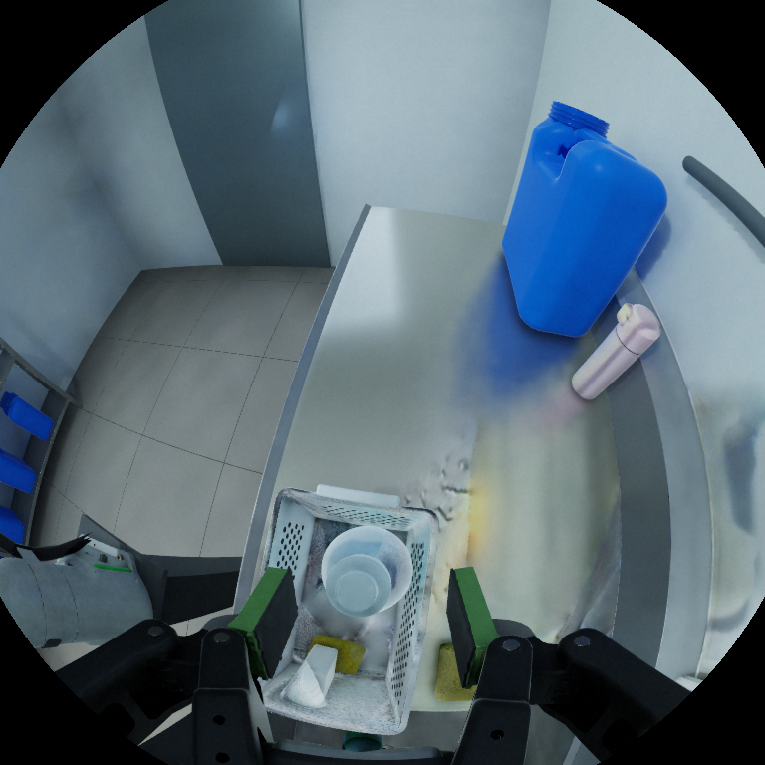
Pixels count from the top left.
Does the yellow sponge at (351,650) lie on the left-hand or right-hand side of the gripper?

Left.

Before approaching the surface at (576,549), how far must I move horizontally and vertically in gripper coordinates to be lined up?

0.294 metres right, 0.152 metres down.

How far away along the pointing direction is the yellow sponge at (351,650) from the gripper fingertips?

0.179 metres.

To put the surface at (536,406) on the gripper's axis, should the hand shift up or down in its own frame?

Up.

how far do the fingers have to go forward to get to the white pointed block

0.131 metres.

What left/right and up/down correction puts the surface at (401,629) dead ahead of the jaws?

0.027 metres right, 0.191 metres down.

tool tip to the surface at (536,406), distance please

0.446 metres.

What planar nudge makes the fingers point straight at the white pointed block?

0.059 metres left, 0.212 metres down.

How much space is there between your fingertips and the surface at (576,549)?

0.415 metres.

